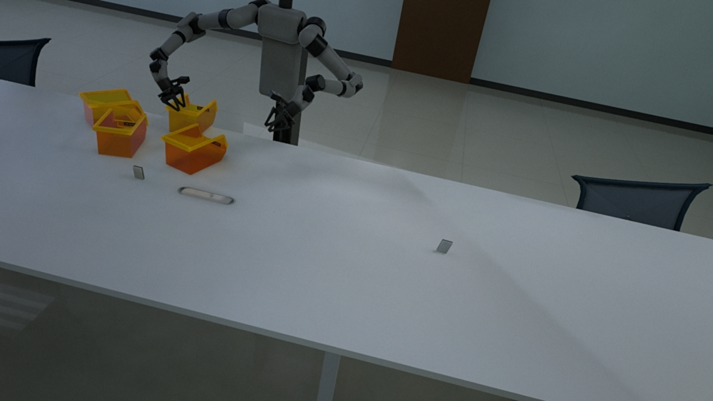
Input: Hey, which is nearer the camera, the yellow-orange bin at (x=197, y=153) or the surface at (x=403, y=312)?
Output: the surface at (x=403, y=312)
Input: Hey, which is nearer the camera, the cable port at (x=198, y=195) or the surface at (x=322, y=305)?
Output: the surface at (x=322, y=305)
Input: Hey, which is nearer the camera, the surface at (x=204, y=245) or the surface at (x=430, y=362)?
Output: the surface at (x=430, y=362)
